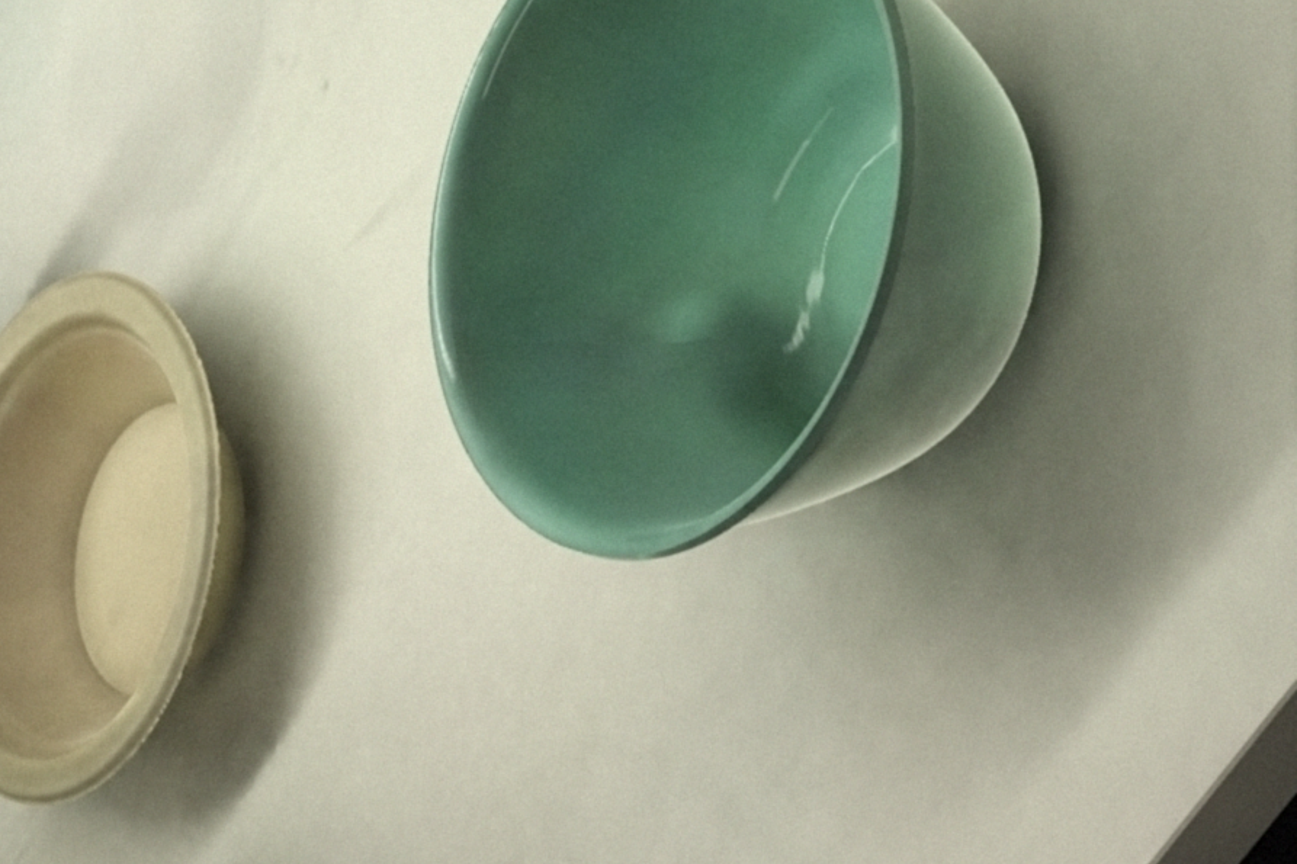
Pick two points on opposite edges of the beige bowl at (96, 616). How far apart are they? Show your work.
Actual size ≈ 15.8 cm
Opposite edges: (23, 804), (139, 280)
Size in the image = √((139 − 23)² + (804 − 280)²) = 537 px
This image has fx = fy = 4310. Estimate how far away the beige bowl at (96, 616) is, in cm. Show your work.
Distance = focal length × actual size ÷ size in the image = 4310 × 15.8 ÷ 537 = 126.8 cm
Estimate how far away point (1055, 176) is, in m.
1.030
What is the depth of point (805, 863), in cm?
105.7
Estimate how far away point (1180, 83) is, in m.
1.004
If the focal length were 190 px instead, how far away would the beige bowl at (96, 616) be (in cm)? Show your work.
Distance = focal length × actual size ÷ size in the image = 190 × 15.8 ÷ 537 = 5.6 cm
